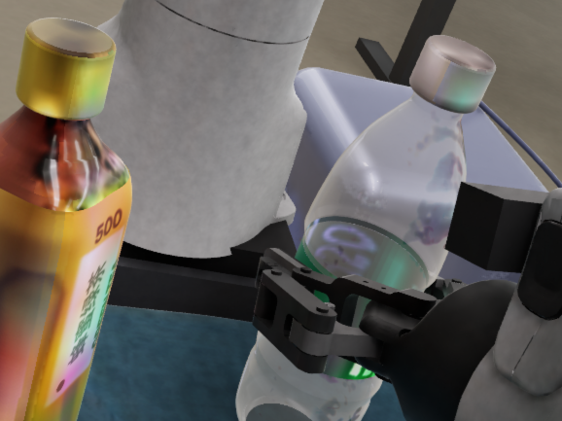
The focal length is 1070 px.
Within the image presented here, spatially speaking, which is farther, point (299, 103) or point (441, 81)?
point (299, 103)

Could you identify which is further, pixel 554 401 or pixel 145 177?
pixel 145 177

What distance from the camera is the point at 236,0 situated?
581 millimetres

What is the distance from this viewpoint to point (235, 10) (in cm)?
58.4

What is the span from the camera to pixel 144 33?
0.608 m

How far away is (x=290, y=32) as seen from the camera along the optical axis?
1.990ft

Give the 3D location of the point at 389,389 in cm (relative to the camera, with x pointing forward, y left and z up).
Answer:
(63.0, -6.4, -10.6)

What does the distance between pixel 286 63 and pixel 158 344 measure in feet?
0.580

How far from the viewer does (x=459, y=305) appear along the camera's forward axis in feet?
1.331

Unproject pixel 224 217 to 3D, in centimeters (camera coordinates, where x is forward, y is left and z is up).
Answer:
(65.4, 3.5, -0.4)

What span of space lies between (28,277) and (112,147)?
0.792 ft

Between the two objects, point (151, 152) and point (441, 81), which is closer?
point (441, 81)

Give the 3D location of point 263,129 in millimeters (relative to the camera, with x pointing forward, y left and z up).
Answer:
(642, 10, 48)

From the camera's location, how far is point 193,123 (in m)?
0.617

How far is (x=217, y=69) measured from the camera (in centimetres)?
60.1

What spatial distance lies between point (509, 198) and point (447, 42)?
12.1 cm

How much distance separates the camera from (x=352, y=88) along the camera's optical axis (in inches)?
36.32

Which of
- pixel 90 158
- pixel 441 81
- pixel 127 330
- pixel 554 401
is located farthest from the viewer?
pixel 127 330

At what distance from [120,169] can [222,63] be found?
0.634 ft

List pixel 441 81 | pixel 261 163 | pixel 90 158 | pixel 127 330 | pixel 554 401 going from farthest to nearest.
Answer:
pixel 261 163, pixel 127 330, pixel 441 81, pixel 90 158, pixel 554 401

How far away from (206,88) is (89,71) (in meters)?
0.225

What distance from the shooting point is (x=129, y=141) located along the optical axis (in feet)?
2.060

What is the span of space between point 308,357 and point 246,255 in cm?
25.8
